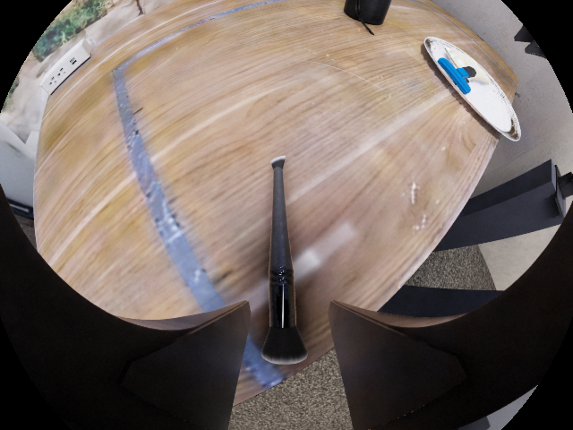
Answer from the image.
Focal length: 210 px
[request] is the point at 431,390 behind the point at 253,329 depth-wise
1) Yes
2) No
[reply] 2
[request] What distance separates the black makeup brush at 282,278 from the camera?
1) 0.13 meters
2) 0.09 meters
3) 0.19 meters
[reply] 1
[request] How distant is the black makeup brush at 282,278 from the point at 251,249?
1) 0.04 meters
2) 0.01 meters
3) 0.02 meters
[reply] 1
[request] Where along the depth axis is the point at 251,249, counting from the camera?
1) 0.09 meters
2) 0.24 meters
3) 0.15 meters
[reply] 3
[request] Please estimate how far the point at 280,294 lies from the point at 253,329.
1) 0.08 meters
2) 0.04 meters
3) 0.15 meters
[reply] 2
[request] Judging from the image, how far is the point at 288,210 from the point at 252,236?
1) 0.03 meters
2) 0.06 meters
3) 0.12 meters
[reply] 1
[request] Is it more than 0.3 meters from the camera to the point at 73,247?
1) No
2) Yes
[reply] 1
